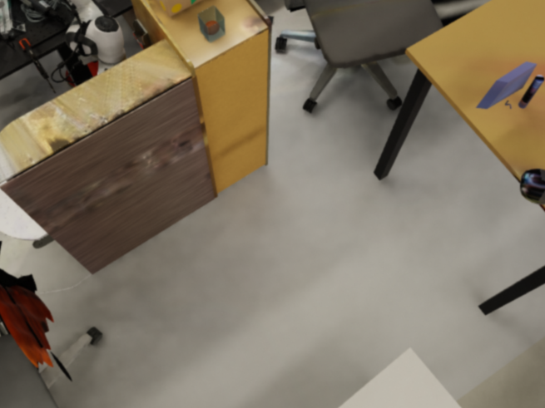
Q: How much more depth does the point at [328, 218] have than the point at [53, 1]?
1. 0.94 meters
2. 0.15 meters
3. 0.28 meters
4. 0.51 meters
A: 4
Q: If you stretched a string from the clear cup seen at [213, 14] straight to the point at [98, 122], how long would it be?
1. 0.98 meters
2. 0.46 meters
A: 2
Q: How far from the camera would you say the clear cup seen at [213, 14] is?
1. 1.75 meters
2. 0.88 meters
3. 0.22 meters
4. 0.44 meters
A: 1
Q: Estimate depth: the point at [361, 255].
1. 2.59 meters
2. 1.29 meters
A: 1
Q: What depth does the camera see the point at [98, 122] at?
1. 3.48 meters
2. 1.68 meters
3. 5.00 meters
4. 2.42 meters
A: 2
